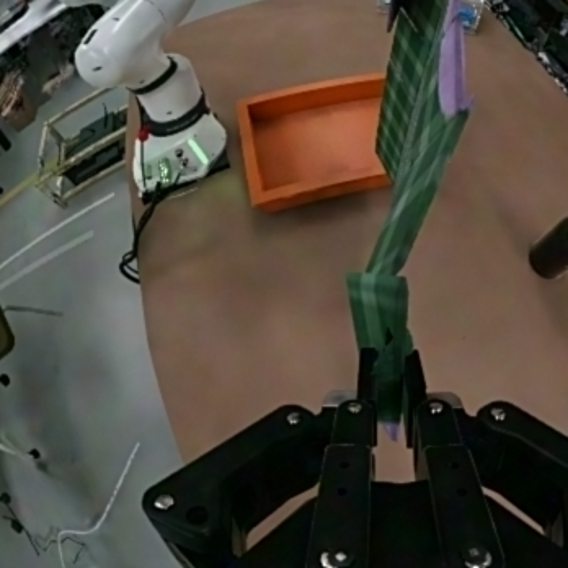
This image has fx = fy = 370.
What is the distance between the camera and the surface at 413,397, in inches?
The camera is 4.4 in from the surface at 413,397.
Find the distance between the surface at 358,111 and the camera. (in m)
It's roughly 0.765 m from the lens.
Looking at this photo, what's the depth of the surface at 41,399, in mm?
I'd estimate 1478 mm.
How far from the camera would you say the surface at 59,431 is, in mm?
Maybe 1413 mm.
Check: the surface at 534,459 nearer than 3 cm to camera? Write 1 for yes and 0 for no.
0
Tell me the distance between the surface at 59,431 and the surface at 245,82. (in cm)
About 159.8 cm.
